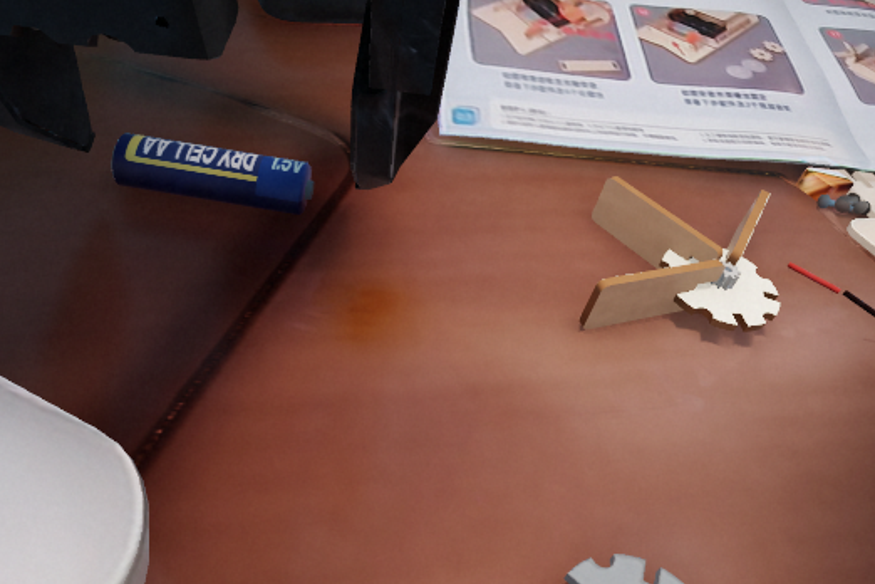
What width must the gripper clear to close on the blue battery at (270, 182) (centimetres)?
1.3 cm

real length of the blue battery at (270, 182) (centimetres)?
I'd guess 5.1 cm.

Which one's nearer, the orange small block at (837, 183) or the partly assembled paddle wheel at (698, 269)?
I'd say the partly assembled paddle wheel.

Guess how far the blue battery at (270, 182) is from the lens. (in centimetres)
Estimated at 16.6 cm.

